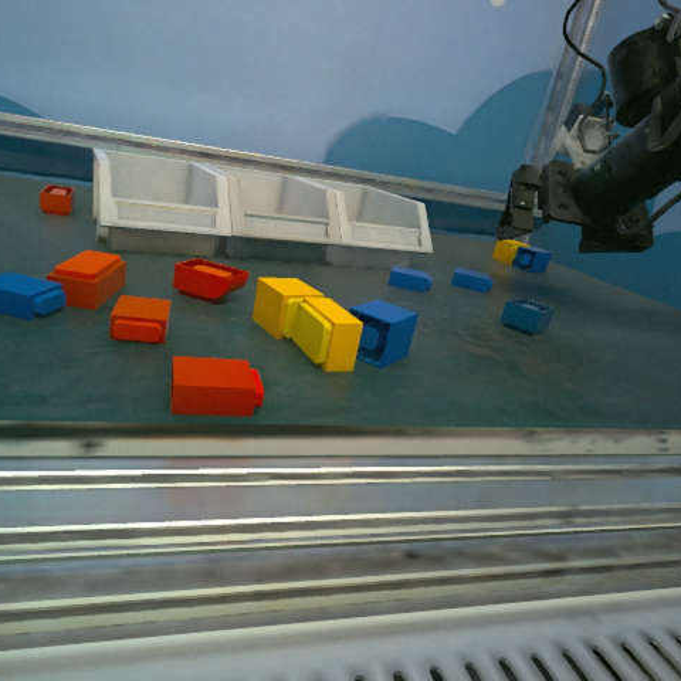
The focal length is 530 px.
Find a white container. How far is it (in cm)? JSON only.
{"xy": [190, 214], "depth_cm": 50.8}
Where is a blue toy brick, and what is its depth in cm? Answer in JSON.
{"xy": [529, 325], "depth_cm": 46.0}
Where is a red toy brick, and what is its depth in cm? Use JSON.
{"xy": [226, 383], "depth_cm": 25.0}
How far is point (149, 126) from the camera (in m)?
0.830
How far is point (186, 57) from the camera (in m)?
0.806
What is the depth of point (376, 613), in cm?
16.3
